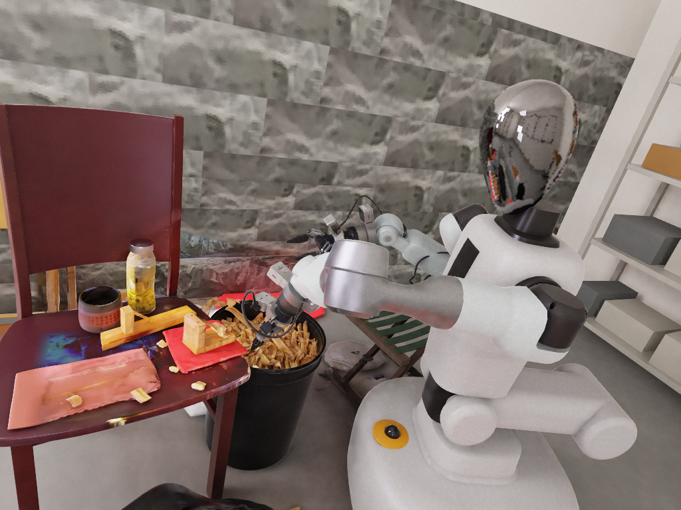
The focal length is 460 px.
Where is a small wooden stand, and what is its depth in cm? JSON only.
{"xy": [193, 333], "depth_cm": 103.3}
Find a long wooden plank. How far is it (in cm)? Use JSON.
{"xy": [133, 333], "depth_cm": 105.7}
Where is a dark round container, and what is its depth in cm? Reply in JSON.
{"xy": [106, 303], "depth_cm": 109.5}
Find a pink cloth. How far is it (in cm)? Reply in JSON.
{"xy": [100, 375], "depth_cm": 93.5}
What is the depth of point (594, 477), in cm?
155.3
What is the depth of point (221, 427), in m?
1.079
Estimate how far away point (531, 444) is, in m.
1.241
